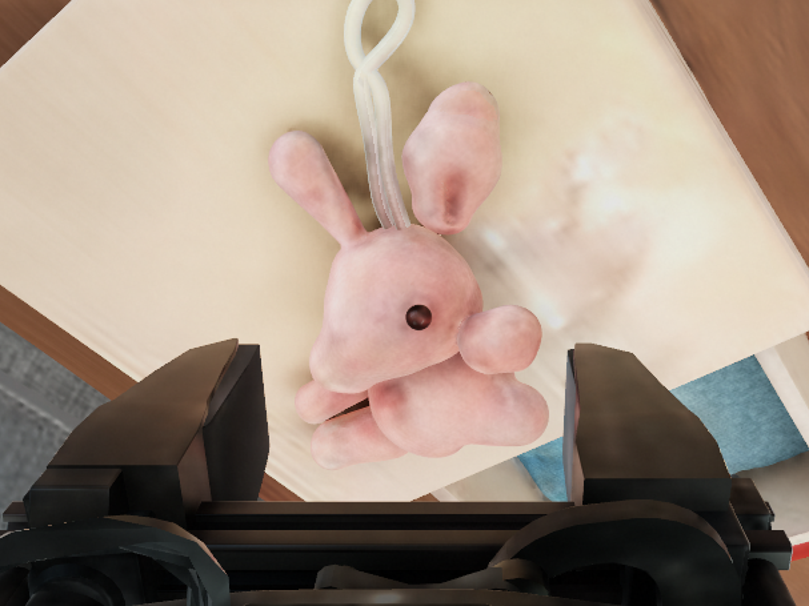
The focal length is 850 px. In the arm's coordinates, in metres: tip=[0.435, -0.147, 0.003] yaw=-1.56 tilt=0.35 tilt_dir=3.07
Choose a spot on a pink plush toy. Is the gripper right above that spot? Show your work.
Pink plush toy: at (447, 397)
Spot straight below the gripper: (421, 299)
Gap right in the image ~ 0.005 m
Gap up in the image ~ -0.030 m
Image right, in the arm's axes = (cos(yaw), sin(yaw)) = (cos(-1.56), sin(-1.56)) = (0.011, -1.000)
Image up, in the arm's axes = (-sin(yaw), cos(yaw)) = (1.000, 0.011)
Move = gap right * image right + gap up * image up = 0.005 * (0.011, -1.000) + (-0.030) * (1.000, 0.011) = (-0.030, -0.005) m
Goal = tip + move = (0.435, -0.147) + (-0.030, -0.005) = (0.405, -0.152) m
Distance to move = sqrt((-0.030)**2 + (-0.005)**2) = 0.030 m
Lined up (within 0.02 m)? 0.030 >= 0.02, so no
